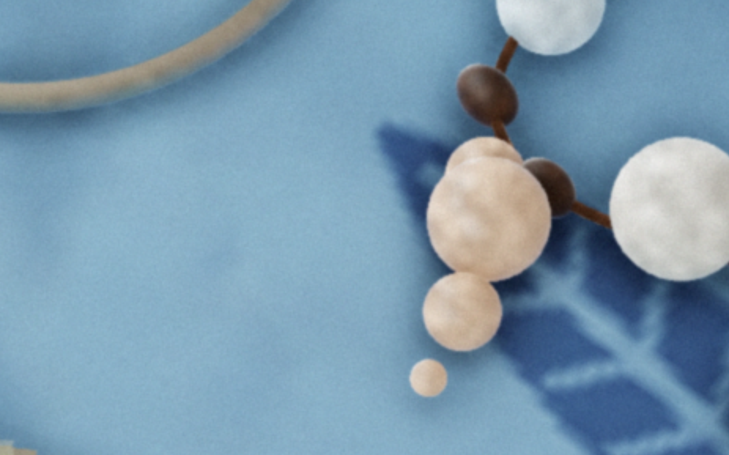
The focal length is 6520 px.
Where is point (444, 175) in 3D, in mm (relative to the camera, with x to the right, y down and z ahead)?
(8, -5, 634)

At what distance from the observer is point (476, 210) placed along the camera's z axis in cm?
62.8

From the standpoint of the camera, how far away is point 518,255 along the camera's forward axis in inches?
24.80

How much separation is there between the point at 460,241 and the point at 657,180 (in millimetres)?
20

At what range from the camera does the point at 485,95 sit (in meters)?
0.638

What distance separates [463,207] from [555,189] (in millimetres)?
11

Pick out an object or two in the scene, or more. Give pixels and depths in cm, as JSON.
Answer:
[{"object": "bead bracelet", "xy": [477, 196], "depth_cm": 62.8}]

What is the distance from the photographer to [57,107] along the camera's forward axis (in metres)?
0.642

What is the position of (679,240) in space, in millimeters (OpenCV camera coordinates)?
(30, 1, 627)

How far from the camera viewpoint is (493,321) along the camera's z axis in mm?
629

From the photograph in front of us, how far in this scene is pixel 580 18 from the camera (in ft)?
2.102

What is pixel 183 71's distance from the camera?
2.111ft

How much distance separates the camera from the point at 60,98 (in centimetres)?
64.1
